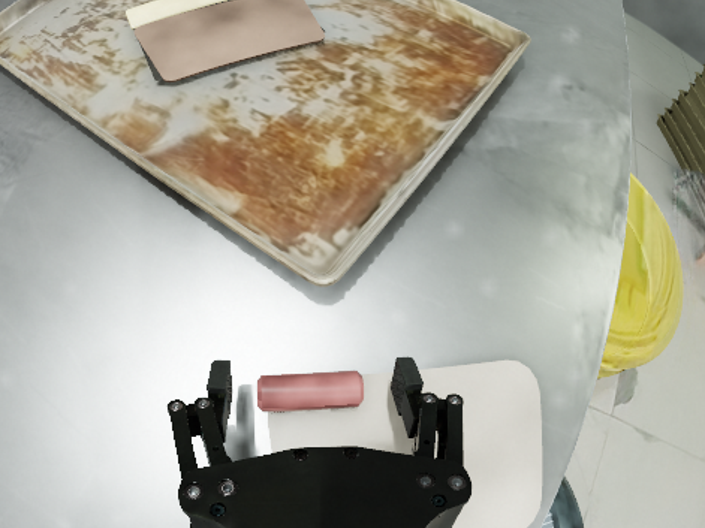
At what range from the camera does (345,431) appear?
208mm

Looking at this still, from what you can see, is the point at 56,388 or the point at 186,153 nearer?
the point at 56,388

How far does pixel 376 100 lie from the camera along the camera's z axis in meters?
0.30

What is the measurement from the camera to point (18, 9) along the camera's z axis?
299 millimetres

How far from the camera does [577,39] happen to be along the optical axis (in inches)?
16.09

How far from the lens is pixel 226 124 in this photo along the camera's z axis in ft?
0.91

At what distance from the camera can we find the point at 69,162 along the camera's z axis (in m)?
0.25

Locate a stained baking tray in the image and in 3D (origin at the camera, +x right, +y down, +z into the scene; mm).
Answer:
(395,90), at (36, -129, 308)

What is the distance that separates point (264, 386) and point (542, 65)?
0.38m

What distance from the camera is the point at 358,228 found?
24.9 centimetres

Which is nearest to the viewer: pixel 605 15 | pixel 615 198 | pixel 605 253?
pixel 605 253

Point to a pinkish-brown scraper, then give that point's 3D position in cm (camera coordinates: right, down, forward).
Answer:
[252,35], at (-7.5, -18.8, 31.3)

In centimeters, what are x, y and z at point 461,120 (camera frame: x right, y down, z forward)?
(7.6, -9.6, 27.9)

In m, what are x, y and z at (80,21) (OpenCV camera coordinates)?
(-0.250, -0.239, 0.311)

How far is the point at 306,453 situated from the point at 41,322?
0.19m

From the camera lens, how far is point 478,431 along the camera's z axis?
0.22 meters

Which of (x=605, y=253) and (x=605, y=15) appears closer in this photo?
(x=605, y=253)

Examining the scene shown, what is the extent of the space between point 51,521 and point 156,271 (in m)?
0.16

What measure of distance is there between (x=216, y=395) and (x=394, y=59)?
291 mm
